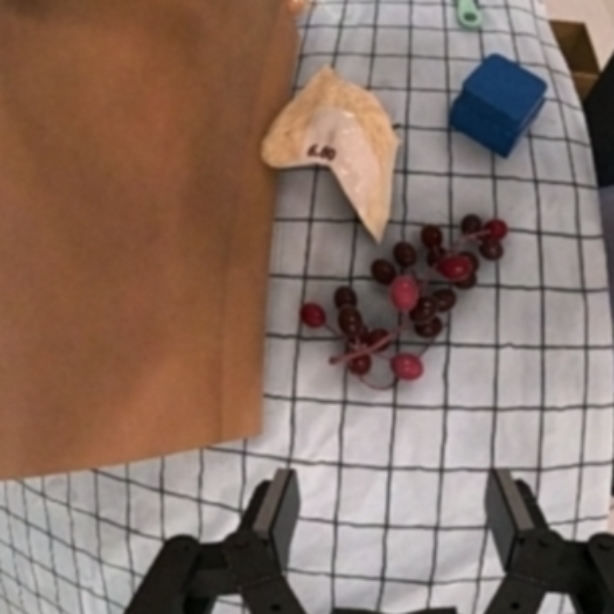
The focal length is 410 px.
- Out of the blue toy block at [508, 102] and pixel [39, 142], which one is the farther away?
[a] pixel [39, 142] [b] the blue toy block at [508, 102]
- [b]
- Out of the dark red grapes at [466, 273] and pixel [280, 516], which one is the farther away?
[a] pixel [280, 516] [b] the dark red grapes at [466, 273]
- [b]
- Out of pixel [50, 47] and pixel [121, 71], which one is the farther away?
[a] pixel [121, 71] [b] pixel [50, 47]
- [a]
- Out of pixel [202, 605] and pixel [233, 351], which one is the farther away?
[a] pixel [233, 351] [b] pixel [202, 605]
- [a]
